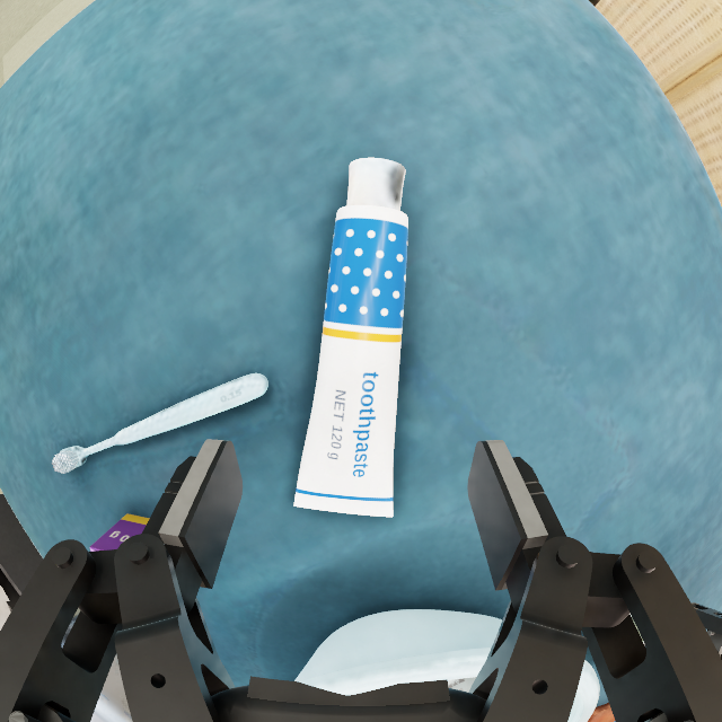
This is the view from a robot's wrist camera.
> what's the real distance point (161, 457) to the light blue toothbrush at pixel (151, 425)
2.5 centimeters
> Let me check the distance from point (49, 524) to point (416, 360).
33.2 centimeters
> What depth does the camera see the light blue toothbrush at pixel (151, 425) at?
20.6 centimeters
> How far is point (161, 457) from me, looking through this camera?
21.6 centimeters
